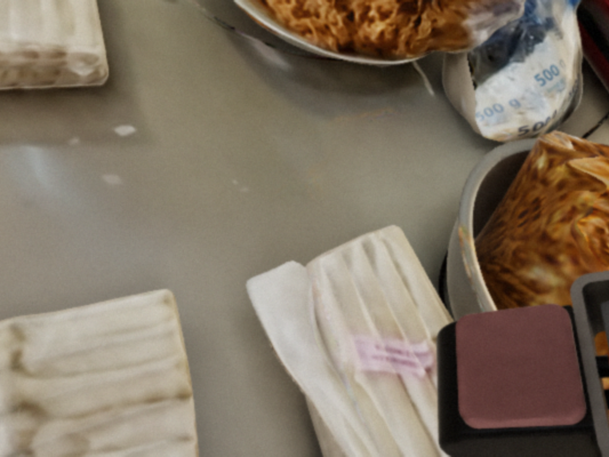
depth at the spot at pixel (x=493, y=152): 41.3 centimetres
the spot at pixel (x=63, y=359) compared to the spot at pixel (x=26, y=15), nearer: the spot at pixel (x=63, y=359)
depth order the spot at pixel (x=608, y=200) vs the spot at pixel (x=129, y=379) - farther: the spot at pixel (x=608, y=200)
the spot at pixel (x=320, y=352) distance from lens: 31.3 centimetres
measured distance the spot at pixel (x=26, y=15) to the spot at pixel (x=608, y=200): 36.1 centimetres
estimated 3D distance, the spot at pixel (x=493, y=152) to the spot at pixel (x=149, y=329): 25.8 centimetres
the spot at pixel (x=149, y=329) observed depth: 29.6 centimetres
